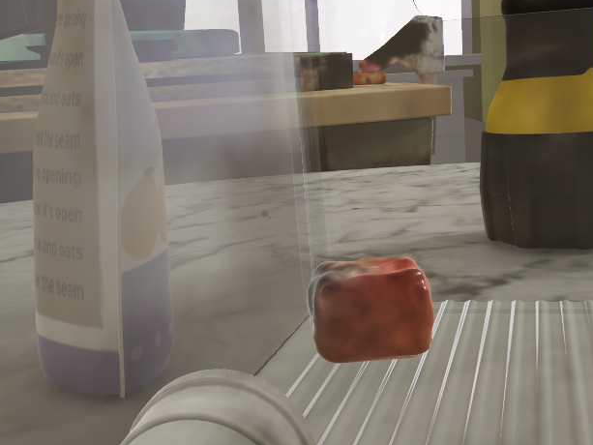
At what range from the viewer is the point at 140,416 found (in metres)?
0.114

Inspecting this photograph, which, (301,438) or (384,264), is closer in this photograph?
(301,438)

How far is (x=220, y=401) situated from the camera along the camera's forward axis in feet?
0.347

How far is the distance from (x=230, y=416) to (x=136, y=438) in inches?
0.46

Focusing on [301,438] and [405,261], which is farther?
[405,261]

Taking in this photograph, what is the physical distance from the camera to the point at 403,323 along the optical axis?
18.5 centimetres

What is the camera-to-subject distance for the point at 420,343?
18.5 cm

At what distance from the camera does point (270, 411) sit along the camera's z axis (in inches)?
4.28

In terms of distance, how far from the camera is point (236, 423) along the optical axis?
0.102 metres

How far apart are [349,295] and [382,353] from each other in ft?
0.051

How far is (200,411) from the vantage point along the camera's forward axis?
10.2 centimetres

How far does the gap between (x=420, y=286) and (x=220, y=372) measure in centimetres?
8.1

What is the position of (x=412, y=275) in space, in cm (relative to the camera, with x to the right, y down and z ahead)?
(2.6, 1.2, 18.5)

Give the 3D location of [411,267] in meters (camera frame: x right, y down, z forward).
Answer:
(0.027, 0.010, 0.192)

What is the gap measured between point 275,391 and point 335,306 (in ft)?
0.236

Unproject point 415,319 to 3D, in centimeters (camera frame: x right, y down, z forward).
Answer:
(2.7, 2.2, 18.5)

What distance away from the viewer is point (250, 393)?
11.0 centimetres

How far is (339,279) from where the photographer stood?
0.615 feet
